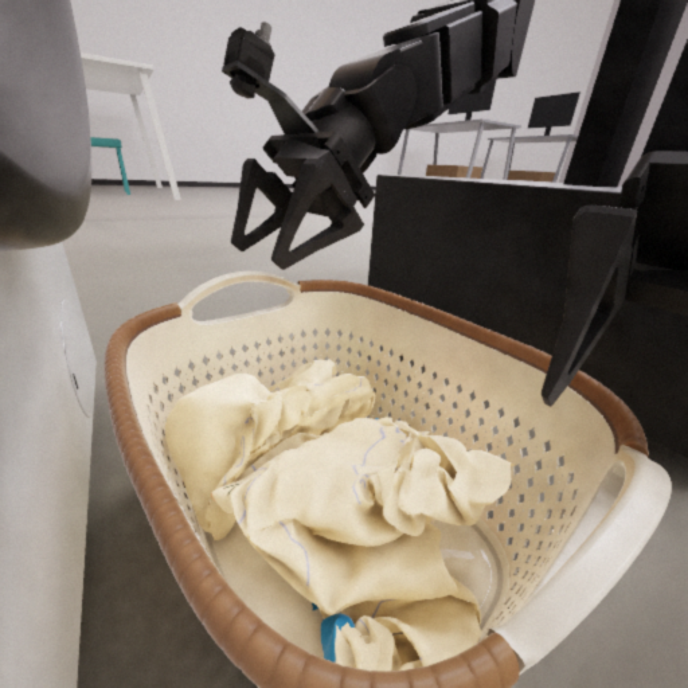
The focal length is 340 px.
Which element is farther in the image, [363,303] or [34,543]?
[363,303]

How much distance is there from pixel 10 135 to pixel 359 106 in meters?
0.275

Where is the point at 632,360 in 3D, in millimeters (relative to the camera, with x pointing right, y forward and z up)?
(274, 324, -16)

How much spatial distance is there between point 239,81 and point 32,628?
12.29 inches

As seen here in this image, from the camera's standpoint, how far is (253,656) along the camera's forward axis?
81 millimetres

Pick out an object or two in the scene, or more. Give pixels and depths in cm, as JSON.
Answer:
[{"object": "cream clothes", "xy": [384, 500], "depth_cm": 18.5}]

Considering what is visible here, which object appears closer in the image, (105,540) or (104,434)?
(105,540)

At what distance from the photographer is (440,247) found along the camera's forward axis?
0.484 meters

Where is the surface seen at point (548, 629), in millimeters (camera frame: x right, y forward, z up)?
(52, 86, -72)

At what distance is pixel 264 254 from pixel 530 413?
991mm

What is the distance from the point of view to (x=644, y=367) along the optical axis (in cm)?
31.7

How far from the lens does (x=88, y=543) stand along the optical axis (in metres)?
0.255

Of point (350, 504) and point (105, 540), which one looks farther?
point (105, 540)

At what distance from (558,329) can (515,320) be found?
5.0cm

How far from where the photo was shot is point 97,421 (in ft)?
1.219

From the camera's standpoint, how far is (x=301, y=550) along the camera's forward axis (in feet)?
0.631

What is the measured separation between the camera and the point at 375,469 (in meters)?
0.210

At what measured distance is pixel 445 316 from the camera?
27.9cm
